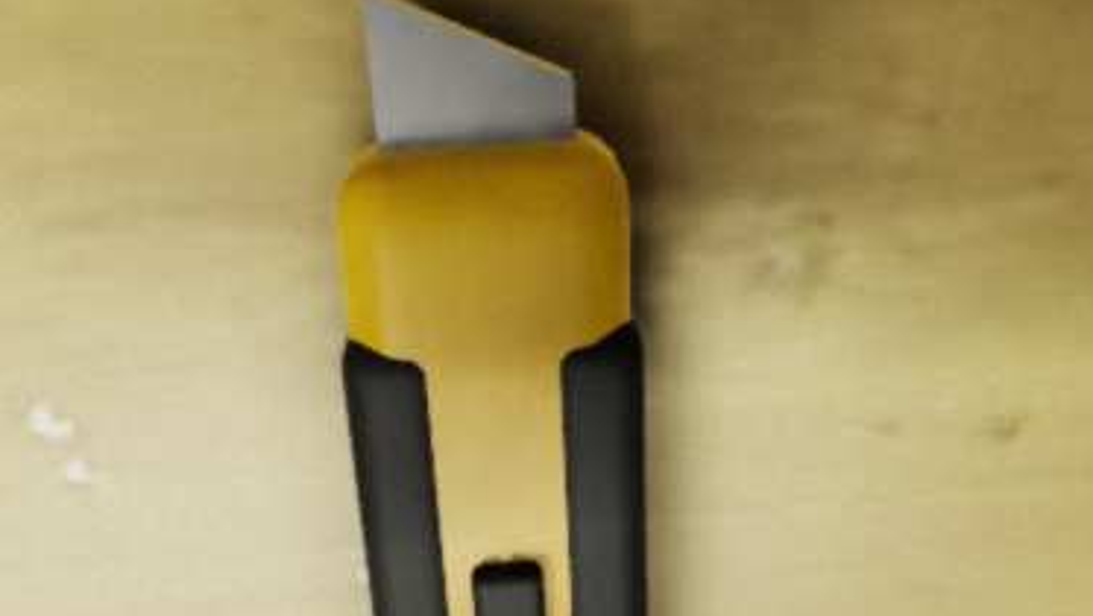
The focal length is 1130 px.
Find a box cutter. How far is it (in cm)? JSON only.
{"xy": [511, 359], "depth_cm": 11.6}
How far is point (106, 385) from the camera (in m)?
0.135
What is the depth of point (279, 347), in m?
0.133
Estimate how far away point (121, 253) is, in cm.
12.8
